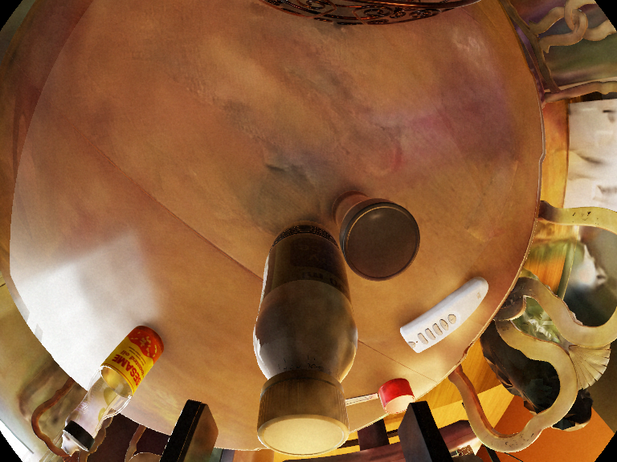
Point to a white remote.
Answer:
[449, 316]

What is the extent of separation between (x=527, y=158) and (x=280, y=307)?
359mm

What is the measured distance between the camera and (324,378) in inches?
3.09

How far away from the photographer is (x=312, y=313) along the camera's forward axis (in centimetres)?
10.7

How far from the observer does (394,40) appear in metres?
0.212

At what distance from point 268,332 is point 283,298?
0.062 ft

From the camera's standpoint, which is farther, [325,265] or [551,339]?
[551,339]

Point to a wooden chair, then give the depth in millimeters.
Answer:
(508,314), 369 millimeters

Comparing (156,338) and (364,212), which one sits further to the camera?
(156,338)

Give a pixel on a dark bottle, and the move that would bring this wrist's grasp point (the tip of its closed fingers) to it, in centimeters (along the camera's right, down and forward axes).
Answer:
[286,330], offset (-0.9, -2.9, 1.7)

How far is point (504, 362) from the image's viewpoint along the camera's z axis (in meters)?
0.777

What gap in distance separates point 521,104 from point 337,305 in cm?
35.6

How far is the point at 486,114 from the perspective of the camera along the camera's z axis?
230 mm

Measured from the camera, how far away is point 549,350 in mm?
260

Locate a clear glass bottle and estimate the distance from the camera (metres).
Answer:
(148, 343), 0.271 metres

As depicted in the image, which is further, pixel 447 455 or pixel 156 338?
pixel 156 338

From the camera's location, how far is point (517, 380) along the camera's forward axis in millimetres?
657

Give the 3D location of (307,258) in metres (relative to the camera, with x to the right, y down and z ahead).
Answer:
(-0.001, 0.017, 0.159)

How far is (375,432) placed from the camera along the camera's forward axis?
1.826 ft

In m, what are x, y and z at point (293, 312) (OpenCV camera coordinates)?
(-0.007, 0.036, 0.108)
